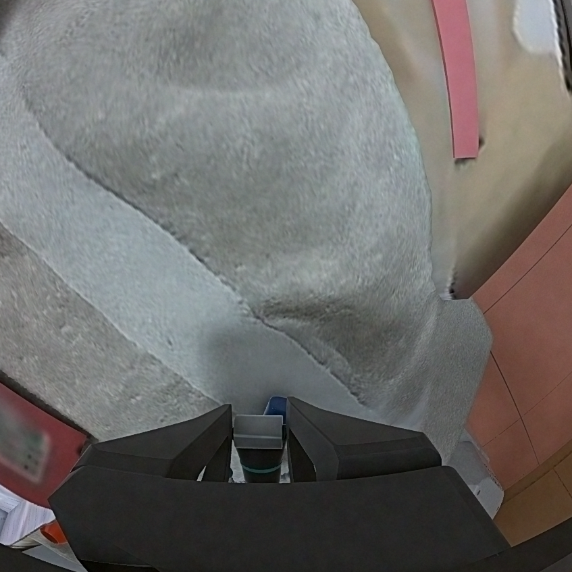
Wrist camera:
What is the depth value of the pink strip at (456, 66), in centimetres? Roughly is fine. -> 11 cm
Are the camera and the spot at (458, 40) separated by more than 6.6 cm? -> yes
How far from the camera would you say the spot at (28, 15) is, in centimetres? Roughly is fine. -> 7 cm
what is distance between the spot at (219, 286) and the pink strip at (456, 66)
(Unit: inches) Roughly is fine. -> 6 in
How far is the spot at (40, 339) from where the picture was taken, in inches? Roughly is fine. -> 5 in
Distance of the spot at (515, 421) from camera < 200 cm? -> yes
